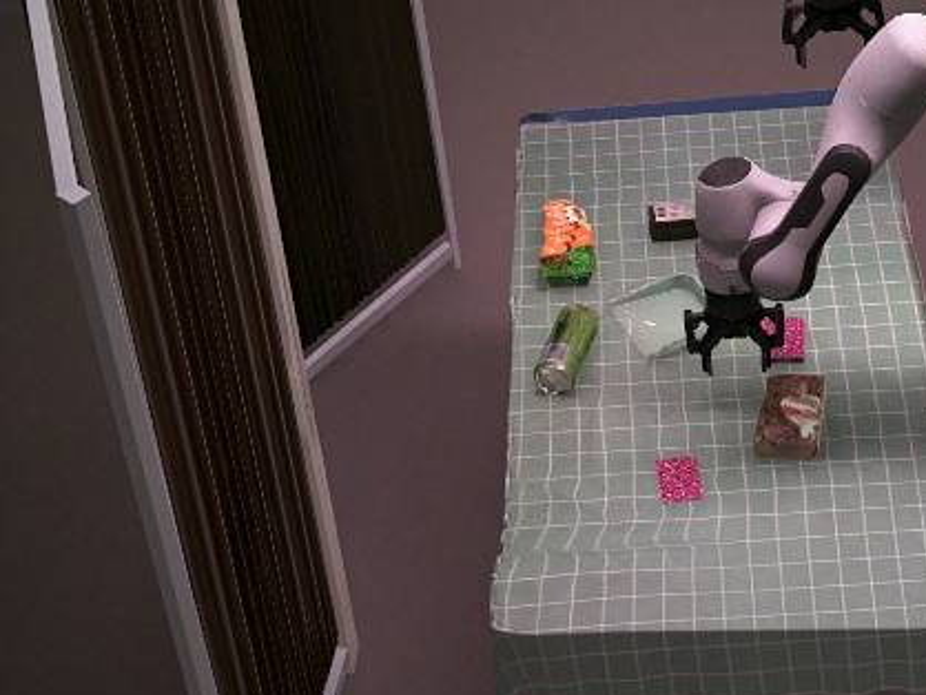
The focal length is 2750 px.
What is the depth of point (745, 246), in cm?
354.4
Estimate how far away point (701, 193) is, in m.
3.58
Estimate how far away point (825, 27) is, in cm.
390.8
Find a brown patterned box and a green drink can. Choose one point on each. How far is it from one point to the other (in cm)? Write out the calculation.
Brown patterned box: at (800, 397), depth ≈ 379.7 cm
Green drink can: at (570, 344), depth ≈ 387.3 cm
Difference across the image ≈ 33.0 cm
Depth difference = 387.3 - 379.7 = 7.6 cm
Straight-line distance = sqrt(difference across the image^2 + depth difference^2) = sqrt(33.0^2 + 7.6^2) = 33.9 cm
